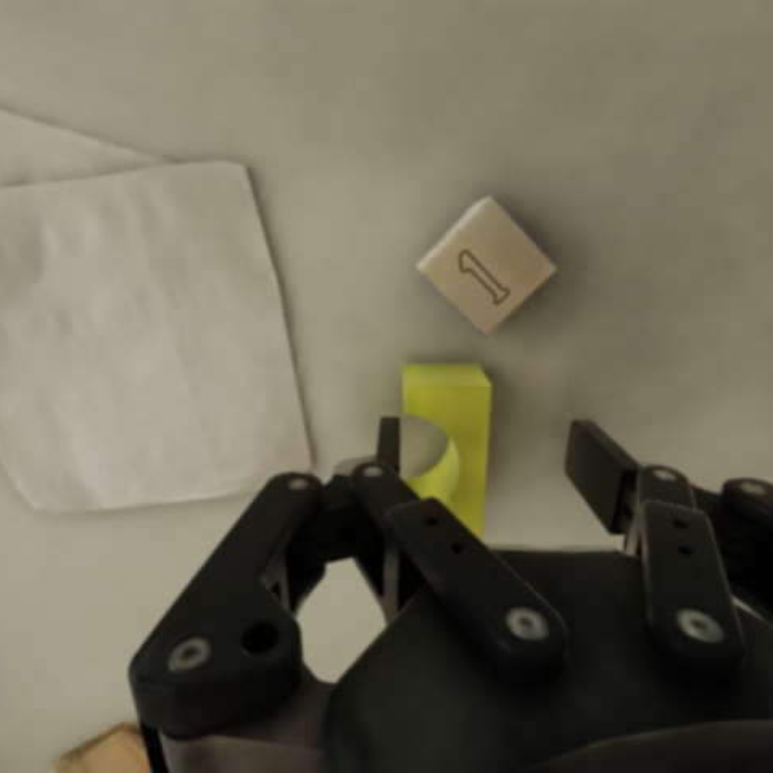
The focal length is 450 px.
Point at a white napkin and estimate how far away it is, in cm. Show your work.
Position in the image: (139, 316)
Edge pixels: (82, 178), (137, 505)
Size in the image = √((137 − 82)² + (505 − 178)²) = 332 px
Actual size ≈ 12.6 cm
Depth = focal length × actual size / size in the image = 450 × 12.6 / 332 = 17.1 cm
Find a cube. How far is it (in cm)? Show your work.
Position in the image: (475, 247)
Edge pixels: (449, 302), (523, 228)
Size in the image = √((523 − 449)² + (302 − 228)²) = 105 px
Actual size ≈ 3.0 cm
Depth = focal length × actual size / size in the image = 450 × 3.0 / 105 = 12.9 cm
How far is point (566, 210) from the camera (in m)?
0.157
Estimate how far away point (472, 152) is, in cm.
15.1
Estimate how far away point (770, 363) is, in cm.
17.4
